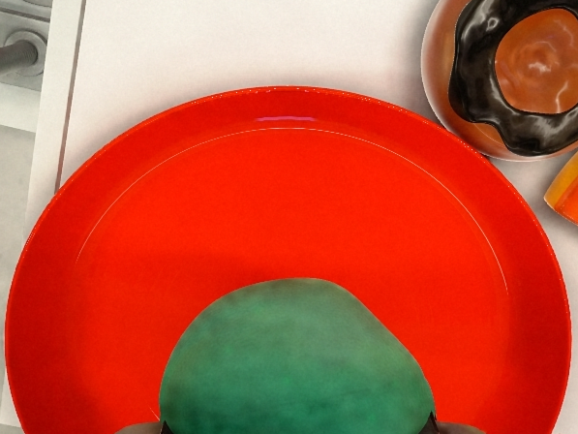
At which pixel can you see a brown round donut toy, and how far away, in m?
(536, 81), 0.196 m

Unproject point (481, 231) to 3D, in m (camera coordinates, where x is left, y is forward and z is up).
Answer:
(-0.064, 0.229, -0.005)

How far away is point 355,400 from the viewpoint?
0.478 ft

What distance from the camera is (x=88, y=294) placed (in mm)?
236

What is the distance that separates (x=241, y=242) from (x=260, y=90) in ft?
0.184

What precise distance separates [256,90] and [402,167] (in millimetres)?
56

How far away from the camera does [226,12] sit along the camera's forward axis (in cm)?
20.9

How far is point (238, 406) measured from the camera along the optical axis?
144 mm

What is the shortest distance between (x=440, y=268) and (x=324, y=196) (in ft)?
0.154

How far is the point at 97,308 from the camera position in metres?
0.238

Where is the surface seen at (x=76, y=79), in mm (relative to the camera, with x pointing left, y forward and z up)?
(66, 215, 43)

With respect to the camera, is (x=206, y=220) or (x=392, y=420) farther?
(x=206, y=220)

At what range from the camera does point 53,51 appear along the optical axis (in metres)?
0.210

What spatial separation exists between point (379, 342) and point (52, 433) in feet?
0.453

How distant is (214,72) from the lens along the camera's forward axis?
21.5 centimetres

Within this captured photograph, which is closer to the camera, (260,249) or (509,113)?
(509,113)

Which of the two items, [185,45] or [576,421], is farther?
[576,421]

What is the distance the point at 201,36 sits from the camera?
211 mm
